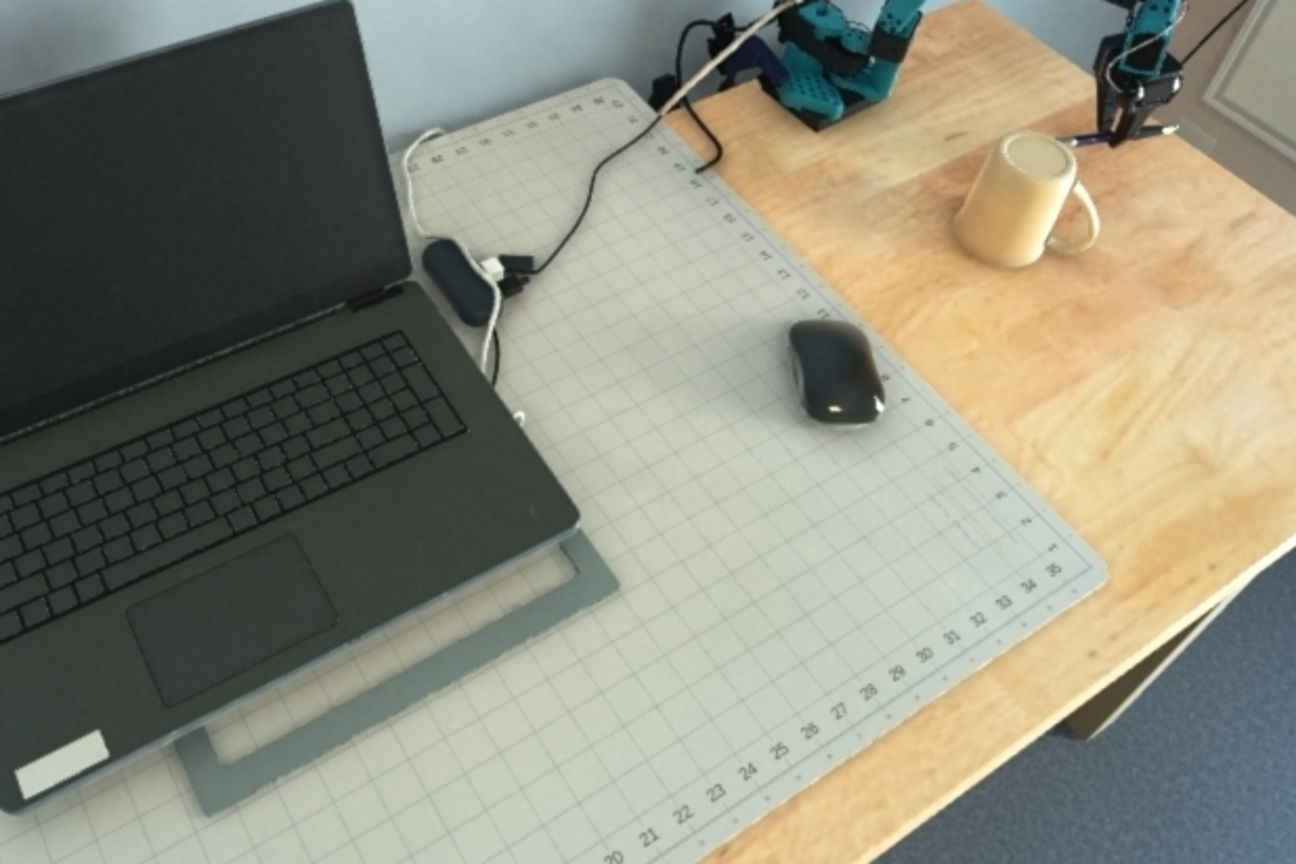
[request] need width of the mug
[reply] 4.4in
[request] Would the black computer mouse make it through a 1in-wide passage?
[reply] No
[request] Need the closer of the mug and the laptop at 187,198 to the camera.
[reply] The laptop
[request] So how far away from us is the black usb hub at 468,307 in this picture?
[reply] 39.2in
